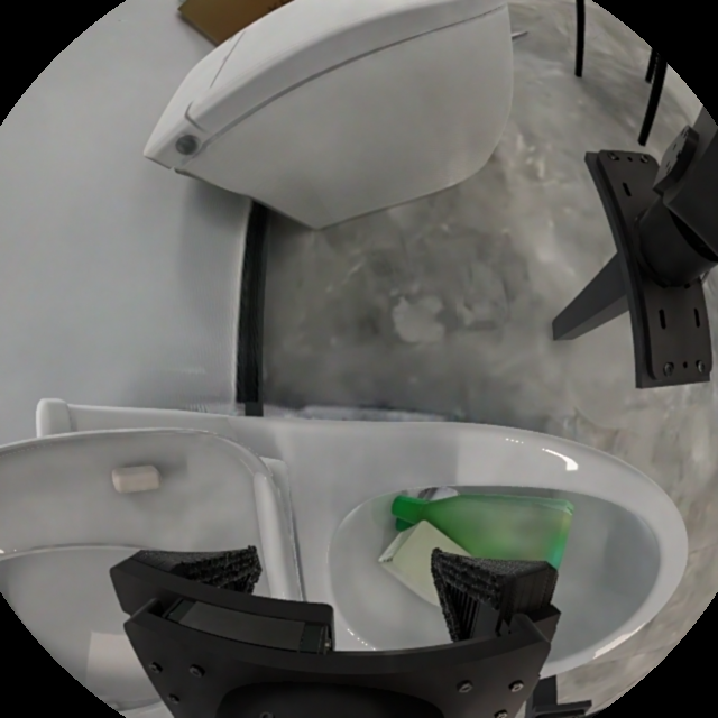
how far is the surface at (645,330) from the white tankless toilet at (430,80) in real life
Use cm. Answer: Around 43.2 cm.
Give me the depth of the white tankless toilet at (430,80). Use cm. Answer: That's 28.9 cm.
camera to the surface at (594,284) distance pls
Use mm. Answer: Close to 265 mm.
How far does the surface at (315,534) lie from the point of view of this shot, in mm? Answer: It's roughly 272 mm from the lens.
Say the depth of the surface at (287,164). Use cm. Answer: I'd estimate 46.5 cm.
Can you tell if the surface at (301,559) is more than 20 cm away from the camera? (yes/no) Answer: Yes
